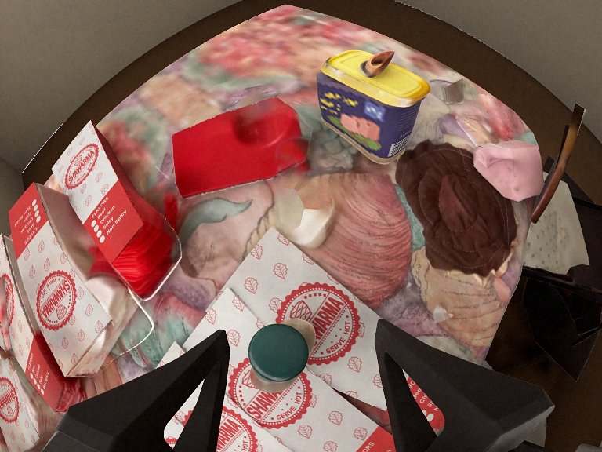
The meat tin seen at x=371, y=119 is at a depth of 246 mm.
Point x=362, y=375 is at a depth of 209 mm.
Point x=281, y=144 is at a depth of 281 mm.
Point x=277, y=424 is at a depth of 192 mm.
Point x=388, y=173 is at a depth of 290 mm.
